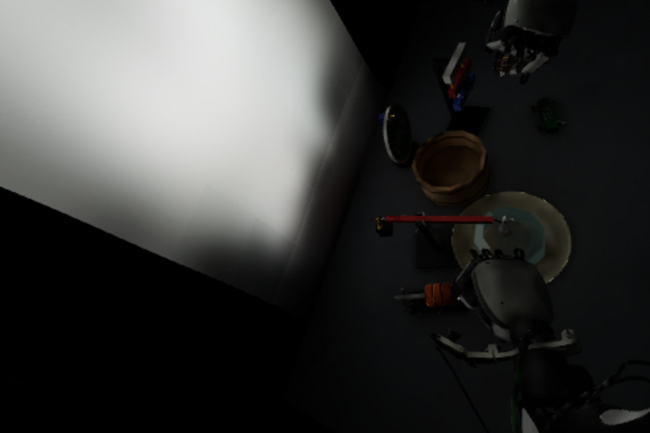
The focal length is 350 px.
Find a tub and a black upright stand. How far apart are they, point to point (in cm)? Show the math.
Tub: pixel (444, 162), depth ≈ 79.5 cm
Black upright stand: pixel (434, 250), depth ≈ 72.9 cm
Gap across the image ≈ 19.6 cm
Depth gap = 79.5 − 72.9 = 6.6 cm
Straight-line distance = √(gap across the image² + depth gap²) = √(19.6² + 6.6²) = 20.7 cm
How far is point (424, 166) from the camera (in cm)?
81.7
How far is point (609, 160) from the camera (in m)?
0.65
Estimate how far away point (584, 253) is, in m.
0.60
